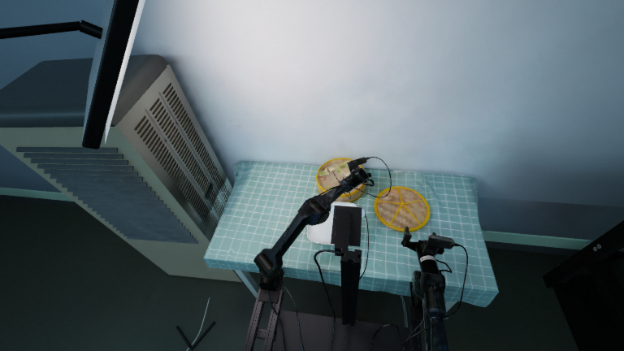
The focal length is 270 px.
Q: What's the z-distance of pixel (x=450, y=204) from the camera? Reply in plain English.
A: Roughly 132 centimetres from the viewpoint.
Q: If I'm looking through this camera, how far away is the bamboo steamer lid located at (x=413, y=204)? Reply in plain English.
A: 130 centimetres.
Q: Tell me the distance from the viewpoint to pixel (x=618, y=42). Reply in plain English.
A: It's roughly 89 centimetres from the lens.
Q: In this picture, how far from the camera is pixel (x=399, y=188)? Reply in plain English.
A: Roughly 139 centimetres from the viewpoint.
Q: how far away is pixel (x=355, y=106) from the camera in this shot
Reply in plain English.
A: 123 centimetres from the camera.
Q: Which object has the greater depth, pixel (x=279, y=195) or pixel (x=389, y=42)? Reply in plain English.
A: Farther: pixel (x=279, y=195)
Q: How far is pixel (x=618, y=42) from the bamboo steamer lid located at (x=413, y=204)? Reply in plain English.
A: About 87 centimetres, straight-line.
